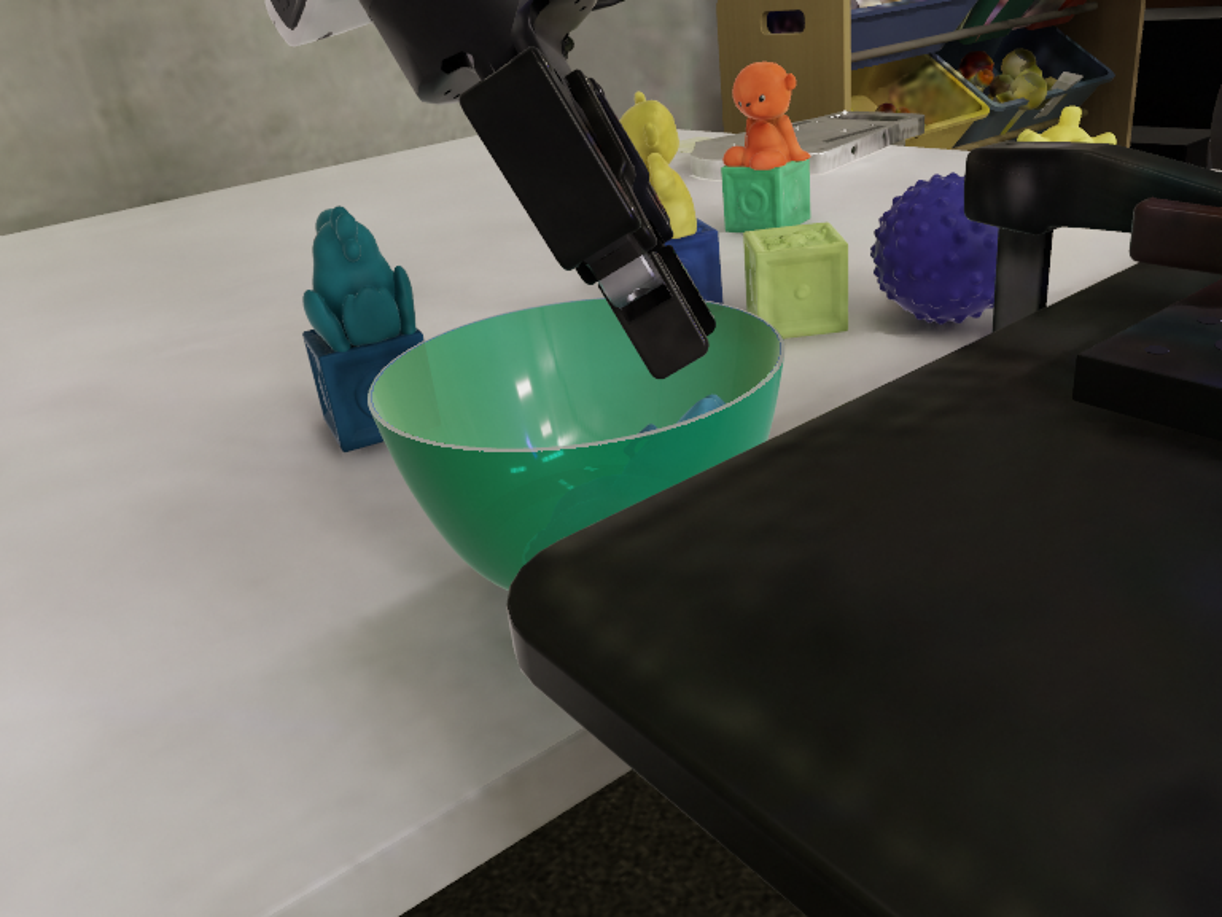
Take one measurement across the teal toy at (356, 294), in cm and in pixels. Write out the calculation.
Real size ≈ 6.8 cm
Edges: (334, 207), (369, 343)
Apparent size = √((369 − 334)² + (343 − 207)²) = 140 px
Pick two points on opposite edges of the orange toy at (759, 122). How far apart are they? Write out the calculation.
Real size ≈ 8.2 cm
Edges: (748, 65), (769, 169)
Apparent size = √((769 − 748)² + (169 − 65)²) = 106 px
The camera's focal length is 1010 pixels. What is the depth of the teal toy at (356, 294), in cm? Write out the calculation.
Distance = focal length × real size ÷ apparent size = 1010 × 6.8 ÷ 140 = 49.1 cm
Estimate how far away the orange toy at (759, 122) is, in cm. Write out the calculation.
Distance = focal length × real size ÷ apparent size = 1010 × 8.2 ÷ 106 = 78.1 cm
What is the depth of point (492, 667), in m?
0.35
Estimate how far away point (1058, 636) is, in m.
0.17
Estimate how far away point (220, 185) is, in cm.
135.9
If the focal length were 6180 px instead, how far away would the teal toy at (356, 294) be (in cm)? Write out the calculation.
Distance = focal length × real size ÷ apparent size = 6180 × 6.8 ÷ 140 = 300.2 cm
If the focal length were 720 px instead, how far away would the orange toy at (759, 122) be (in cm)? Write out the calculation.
Distance = focal length × real size ÷ apparent size = 720 × 8.2 ÷ 106 = 55.7 cm
